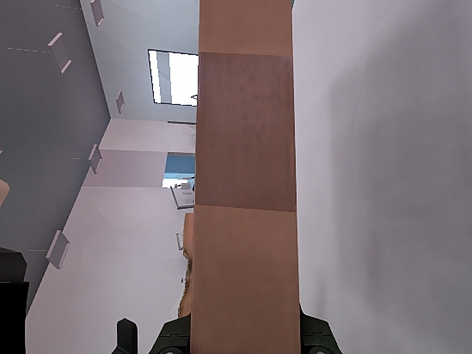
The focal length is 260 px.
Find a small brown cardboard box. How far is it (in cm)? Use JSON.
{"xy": [256, 73], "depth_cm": 13.1}
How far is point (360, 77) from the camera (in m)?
0.284
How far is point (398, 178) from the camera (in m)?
0.226
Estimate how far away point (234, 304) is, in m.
0.116
